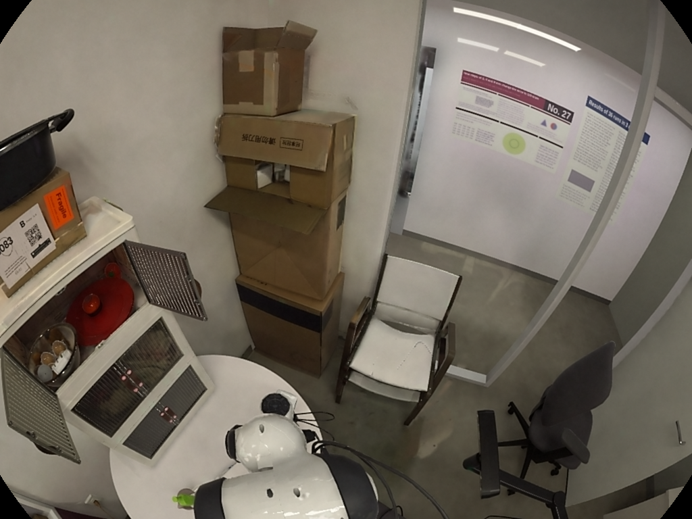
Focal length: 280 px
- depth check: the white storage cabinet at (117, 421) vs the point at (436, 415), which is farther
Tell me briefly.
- Farther: the point at (436, 415)
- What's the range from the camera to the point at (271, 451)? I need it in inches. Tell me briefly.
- About 11.1 inches.
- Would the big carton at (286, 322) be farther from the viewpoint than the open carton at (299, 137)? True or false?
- true
